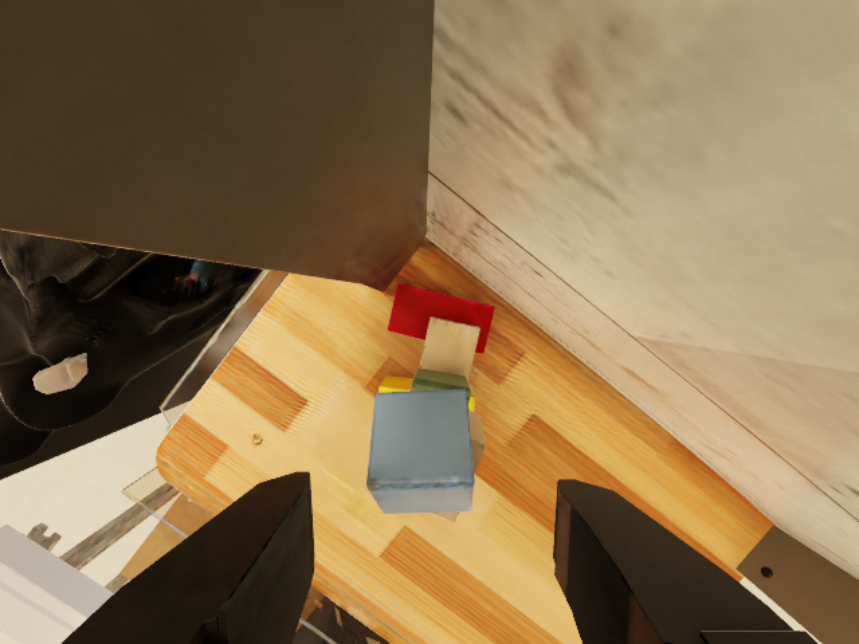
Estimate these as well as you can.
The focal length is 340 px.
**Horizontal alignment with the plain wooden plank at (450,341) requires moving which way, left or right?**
right

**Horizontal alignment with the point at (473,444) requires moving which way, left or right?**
right

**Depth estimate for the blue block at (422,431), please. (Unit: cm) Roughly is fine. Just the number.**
10

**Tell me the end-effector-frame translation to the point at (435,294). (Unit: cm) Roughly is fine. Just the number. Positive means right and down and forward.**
[0, -4, 13]

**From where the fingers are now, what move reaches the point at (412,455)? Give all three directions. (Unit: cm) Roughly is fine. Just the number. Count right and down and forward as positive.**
[-1, 0, 2]

